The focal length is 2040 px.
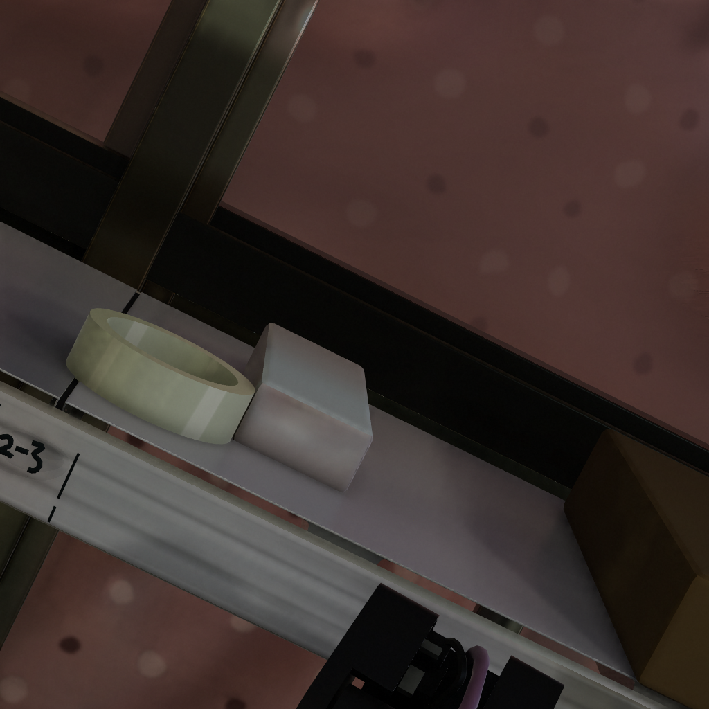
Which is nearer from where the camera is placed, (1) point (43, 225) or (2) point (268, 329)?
(2) point (268, 329)

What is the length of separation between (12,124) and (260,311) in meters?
0.231

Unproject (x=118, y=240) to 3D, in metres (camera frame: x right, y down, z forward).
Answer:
(-0.175, -0.084, 1.513)

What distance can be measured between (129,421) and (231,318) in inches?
20.58

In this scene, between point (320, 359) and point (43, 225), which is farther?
point (43, 225)

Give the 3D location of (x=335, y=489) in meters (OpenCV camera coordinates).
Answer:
(-0.010, 0.072, 1.086)

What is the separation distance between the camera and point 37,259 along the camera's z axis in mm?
1292

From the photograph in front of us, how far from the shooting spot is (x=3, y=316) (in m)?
1.094

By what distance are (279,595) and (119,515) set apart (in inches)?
3.41

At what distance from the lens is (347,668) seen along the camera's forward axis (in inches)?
32.40

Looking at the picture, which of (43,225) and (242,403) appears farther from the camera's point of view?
(43,225)

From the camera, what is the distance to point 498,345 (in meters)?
1.548

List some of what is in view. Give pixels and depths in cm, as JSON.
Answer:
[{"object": "light grey box", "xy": [327, 425], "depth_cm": 107.9}]

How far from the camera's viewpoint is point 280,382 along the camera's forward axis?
3.590ft

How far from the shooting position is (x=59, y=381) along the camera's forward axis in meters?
1.017

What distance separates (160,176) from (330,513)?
21.09 inches

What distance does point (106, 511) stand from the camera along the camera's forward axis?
38.71 inches

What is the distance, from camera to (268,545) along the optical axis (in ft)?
3.236
